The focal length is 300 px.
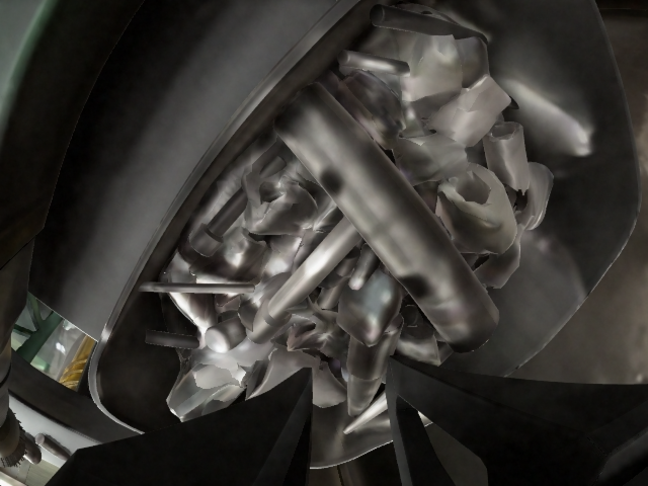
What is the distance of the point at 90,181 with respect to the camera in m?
0.08

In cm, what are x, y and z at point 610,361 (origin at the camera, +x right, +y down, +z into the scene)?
(18.4, 7.7, 12.1)

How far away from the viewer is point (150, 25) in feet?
0.20

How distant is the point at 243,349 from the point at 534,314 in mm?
97

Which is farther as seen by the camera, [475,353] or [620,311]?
[620,311]

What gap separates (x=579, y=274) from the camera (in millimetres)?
79

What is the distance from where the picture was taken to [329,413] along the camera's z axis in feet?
0.39

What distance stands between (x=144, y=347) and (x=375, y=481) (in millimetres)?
196

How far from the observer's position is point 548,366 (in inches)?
6.05

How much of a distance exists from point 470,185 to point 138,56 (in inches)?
4.12

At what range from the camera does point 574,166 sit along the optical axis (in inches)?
2.97

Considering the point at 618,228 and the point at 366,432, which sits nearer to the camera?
the point at 618,228

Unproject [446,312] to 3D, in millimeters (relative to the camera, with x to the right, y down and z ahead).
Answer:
(27, 16, 63)

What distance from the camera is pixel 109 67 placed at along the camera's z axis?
0.07 meters

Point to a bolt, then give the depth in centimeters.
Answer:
(216, 229), 8.2 centimeters

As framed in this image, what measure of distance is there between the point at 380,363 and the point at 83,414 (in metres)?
0.26

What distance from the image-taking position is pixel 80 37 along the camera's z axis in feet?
0.11

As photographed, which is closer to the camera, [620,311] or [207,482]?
[207,482]

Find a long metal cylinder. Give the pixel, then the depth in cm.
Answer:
[274, 316], 8.2 cm

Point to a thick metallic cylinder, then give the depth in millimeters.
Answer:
(362, 169), 62 millimeters
